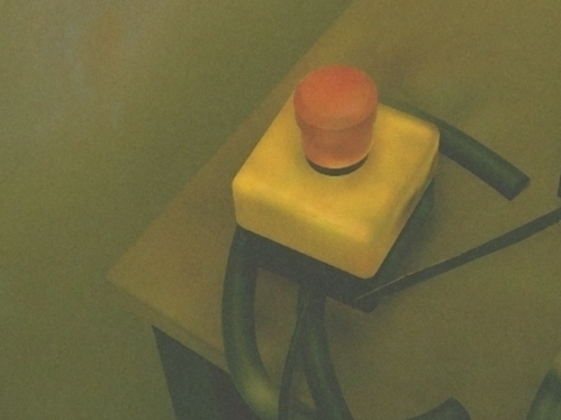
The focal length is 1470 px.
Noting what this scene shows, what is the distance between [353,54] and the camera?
2.569 feet

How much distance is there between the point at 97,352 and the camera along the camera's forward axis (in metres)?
1.02

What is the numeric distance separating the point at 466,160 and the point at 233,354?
15.7 centimetres

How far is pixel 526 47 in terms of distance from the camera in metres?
0.78

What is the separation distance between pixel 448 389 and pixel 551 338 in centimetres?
5.5

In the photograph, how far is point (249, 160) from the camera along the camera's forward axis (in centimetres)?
66.7

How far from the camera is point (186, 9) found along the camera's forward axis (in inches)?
34.47

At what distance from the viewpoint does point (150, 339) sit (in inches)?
42.22

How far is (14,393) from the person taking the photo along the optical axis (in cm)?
96.0

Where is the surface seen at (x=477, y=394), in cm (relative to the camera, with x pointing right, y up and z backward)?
(8.9, -8.3, -66.7)

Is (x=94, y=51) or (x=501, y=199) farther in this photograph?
(x=94, y=51)

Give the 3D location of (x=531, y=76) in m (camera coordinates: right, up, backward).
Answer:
(0.131, 0.070, -0.767)

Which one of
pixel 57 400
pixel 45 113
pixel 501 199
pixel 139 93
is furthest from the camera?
pixel 57 400

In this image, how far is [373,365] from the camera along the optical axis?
0.68 m

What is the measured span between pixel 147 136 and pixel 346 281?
0.28 meters

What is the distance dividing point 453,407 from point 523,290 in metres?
0.08

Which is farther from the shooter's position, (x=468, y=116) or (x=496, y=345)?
(x=468, y=116)
